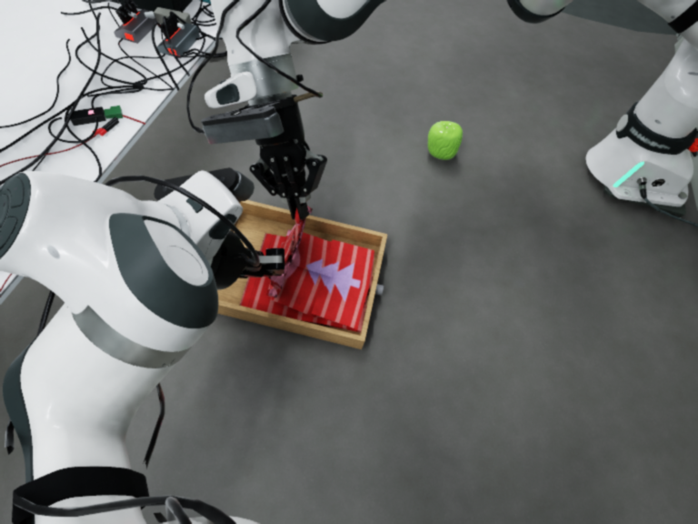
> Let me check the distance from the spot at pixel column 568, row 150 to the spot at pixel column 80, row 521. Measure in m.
1.091 m
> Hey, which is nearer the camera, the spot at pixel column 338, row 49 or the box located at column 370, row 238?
The box located at column 370, row 238
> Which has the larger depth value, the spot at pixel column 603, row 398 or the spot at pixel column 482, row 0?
The spot at pixel column 482, row 0
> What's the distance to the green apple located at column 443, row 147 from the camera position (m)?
0.888 m
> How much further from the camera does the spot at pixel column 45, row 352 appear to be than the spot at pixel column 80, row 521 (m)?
0.056 m
